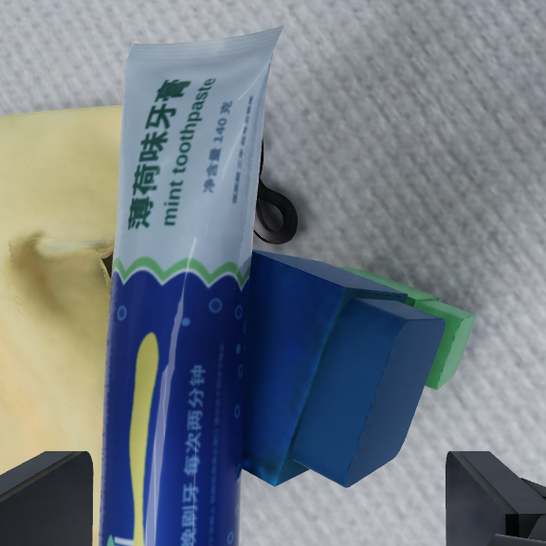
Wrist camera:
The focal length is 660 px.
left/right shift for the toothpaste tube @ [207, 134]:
2.2 centimeters left
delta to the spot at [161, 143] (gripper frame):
3.5 centimeters left, 7.9 centimeters up and 6.4 centimeters forward
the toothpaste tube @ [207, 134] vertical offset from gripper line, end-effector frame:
8.1 centimeters up
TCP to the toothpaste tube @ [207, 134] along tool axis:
6.1 centimeters
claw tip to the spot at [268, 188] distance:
23.7 centimeters
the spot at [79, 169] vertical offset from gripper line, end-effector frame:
9.4 centimeters up
